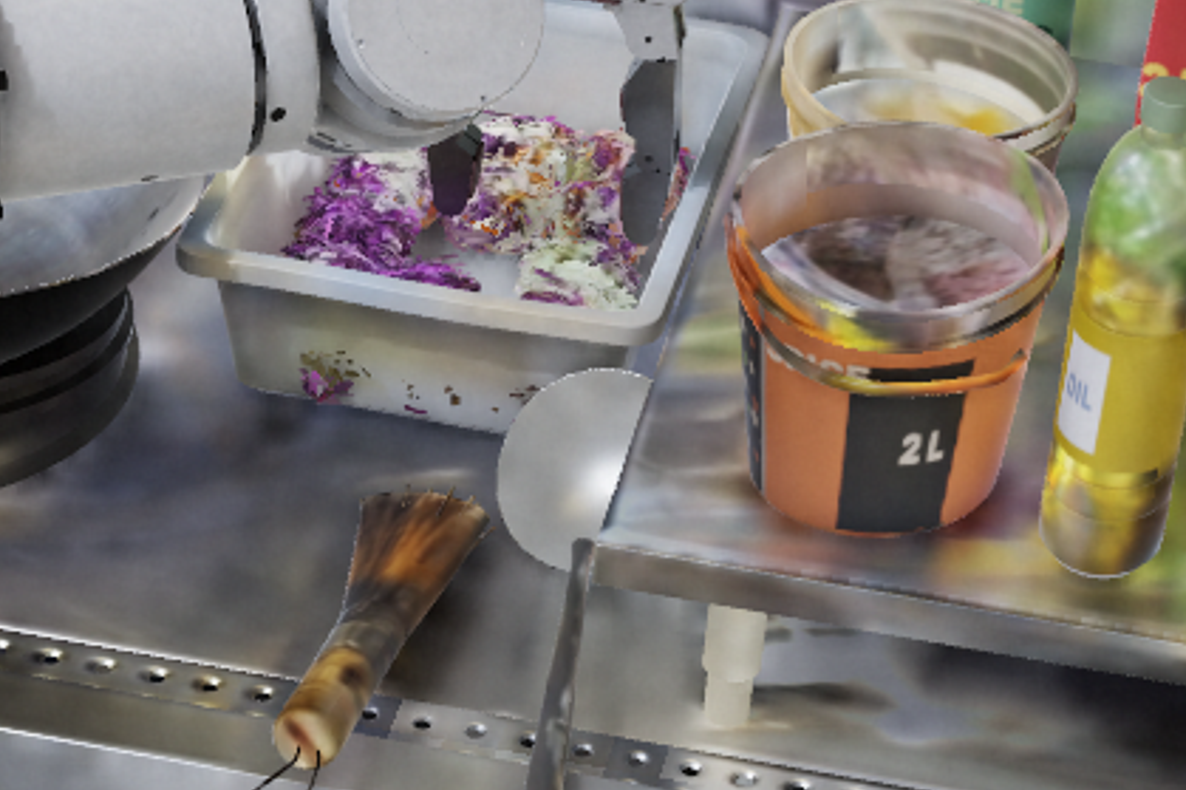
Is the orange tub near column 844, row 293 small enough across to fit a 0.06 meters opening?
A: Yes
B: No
B
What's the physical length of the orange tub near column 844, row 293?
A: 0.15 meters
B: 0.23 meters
B
